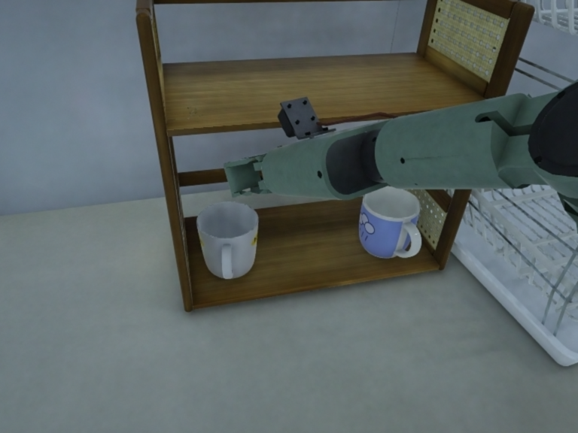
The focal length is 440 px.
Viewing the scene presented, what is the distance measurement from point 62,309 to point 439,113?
1.829ft

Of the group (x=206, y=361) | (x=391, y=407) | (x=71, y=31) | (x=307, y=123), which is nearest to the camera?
(x=307, y=123)

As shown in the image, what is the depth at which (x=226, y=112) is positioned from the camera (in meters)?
0.466

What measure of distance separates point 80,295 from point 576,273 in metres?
0.745

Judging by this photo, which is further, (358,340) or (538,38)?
(538,38)

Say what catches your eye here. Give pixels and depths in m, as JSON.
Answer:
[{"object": "blue mug", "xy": [380, 223], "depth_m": 0.627}, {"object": "white mug", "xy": [234, 232], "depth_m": 0.660}]

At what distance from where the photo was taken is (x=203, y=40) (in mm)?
665

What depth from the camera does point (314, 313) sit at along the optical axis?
23.71 inches

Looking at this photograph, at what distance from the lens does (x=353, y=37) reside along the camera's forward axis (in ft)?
2.371

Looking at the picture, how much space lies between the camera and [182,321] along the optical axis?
58.4 centimetres

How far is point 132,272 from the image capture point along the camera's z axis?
65.2 cm

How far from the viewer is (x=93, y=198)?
77.7cm

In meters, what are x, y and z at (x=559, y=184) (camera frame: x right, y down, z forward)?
(0.113, -0.013, 0.183)

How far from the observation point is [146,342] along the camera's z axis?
556 millimetres

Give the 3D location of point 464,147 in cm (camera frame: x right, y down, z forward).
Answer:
(8.7, -3.4, 21.6)

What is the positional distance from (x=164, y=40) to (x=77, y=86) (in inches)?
5.88

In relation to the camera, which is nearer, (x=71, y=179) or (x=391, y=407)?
(x=391, y=407)

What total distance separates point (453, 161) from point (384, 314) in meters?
0.418
